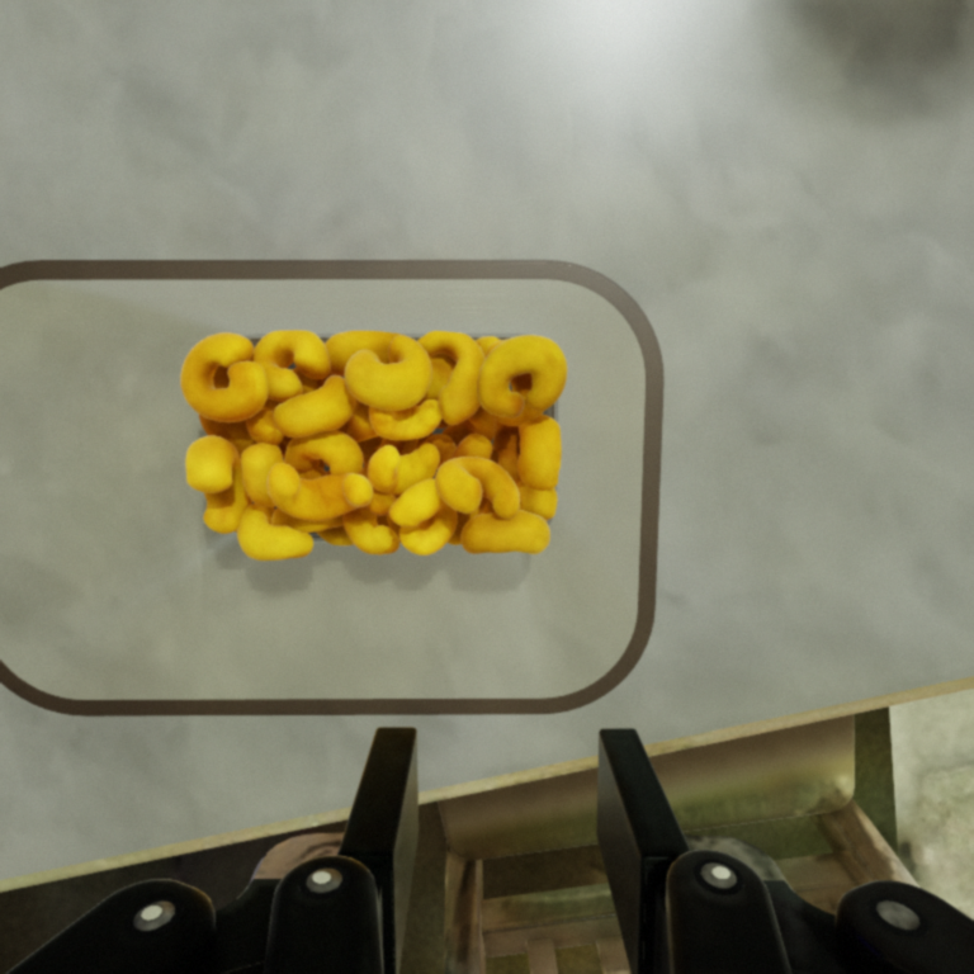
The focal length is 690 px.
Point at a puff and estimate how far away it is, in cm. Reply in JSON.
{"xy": [351, 487], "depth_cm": 25.1}
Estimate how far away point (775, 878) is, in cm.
9.2
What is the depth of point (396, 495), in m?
0.281
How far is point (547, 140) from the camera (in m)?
0.284
